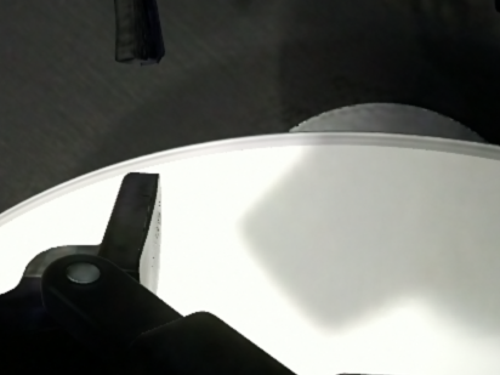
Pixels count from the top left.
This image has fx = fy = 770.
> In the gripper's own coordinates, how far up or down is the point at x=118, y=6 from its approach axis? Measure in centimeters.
down by 3.3
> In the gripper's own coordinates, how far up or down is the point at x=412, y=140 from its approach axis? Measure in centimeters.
down by 8.1
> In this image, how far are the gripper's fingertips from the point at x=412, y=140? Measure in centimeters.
26.5
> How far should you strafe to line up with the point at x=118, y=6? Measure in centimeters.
left by 10.4
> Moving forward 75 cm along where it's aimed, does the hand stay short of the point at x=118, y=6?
No
